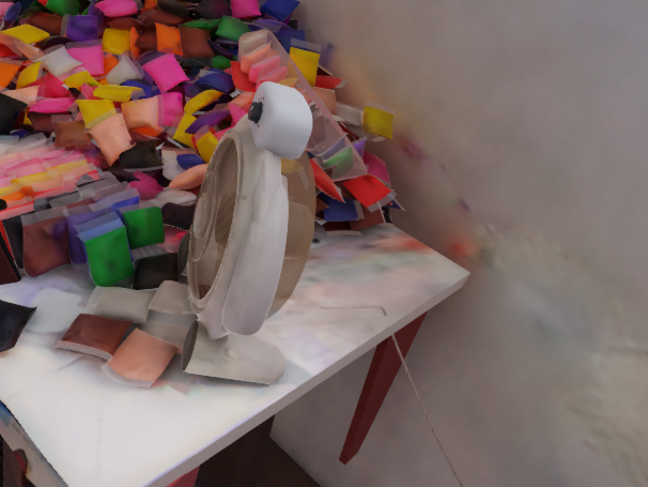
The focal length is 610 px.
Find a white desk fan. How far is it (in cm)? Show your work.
Position in the image: (277, 194)
Edges: (217, 376), (278, 83)
Apparent size = sqrt((278 - 217)**2 + (376 - 83)**2) = 299 px
True size ~ 30.3 cm
Depth = focal length * true size / apparent size = 610 * 30.3 / 299 = 61.8 cm
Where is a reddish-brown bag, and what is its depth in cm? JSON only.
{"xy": [103, 337], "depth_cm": 63.6}
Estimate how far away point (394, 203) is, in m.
1.016
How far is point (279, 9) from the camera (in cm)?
107.3
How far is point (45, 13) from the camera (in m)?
1.034
